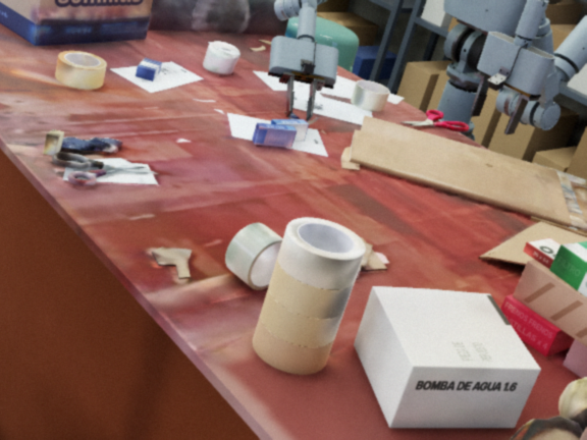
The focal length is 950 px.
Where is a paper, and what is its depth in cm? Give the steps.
Location: (120, 174)
Edge pixels: (103, 175), (154, 178)
Apparent size = sqrt((154 - 103)**2 + (178 - 175)**2) = 51 px
Actual size ~ 9.7 cm
Depth = focal length * actual size / apparent size = 950 * 9.7 / 51 = 180.7 cm
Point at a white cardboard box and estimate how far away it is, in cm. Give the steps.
Location: (417, 376)
Edge pixels: (358, 356), (532, 356)
Apparent size = 532 - 358 = 174 px
Actual size ~ 23.5 cm
Depth = focal length * actual size / apparent size = 950 * 23.5 / 174 = 128.3 cm
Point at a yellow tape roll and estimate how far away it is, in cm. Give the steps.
Location: (71, 74)
Edge pixels: (57, 66), (104, 74)
Apparent size = sqrt((104 - 57)**2 + (74 - 66)**2) = 48 px
Actual size ~ 10.5 cm
Depth = focal length * actual size / apparent size = 950 * 10.5 / 48 = 207.8 cm
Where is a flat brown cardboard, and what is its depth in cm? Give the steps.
Location: (544, 190)
Edge pixels: (351, 141), (576, 199)
Apparent size = sqrt((576 - 351)**2 + (199 - 141)**2) = 232 px
Actual size ~ 51.5 cm
Depth = focal length * actual size / apparent size = 950 * 51.5 / 232 = 210.9 cm
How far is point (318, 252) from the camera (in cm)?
123.3
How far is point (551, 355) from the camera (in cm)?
150.9
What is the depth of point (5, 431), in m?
2.064
